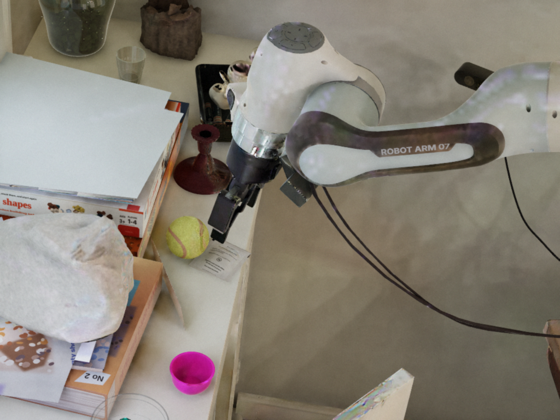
Comparing the papers located at (114, 126) with the brown wood stump located at (173, 35), the nearer to the camera is the papers.
Depth-wise, of the crumpled cloth bag located at (78, 261) and the dark candlestick holder located at (203, 176), the nearer is the crumpled cloth bag.
The distance from the camera to the small glass located at (129, 72) is 204 centimeters.
Relative to the camera, the spot at (343, 180) sits at a depth of 145 centimeters.
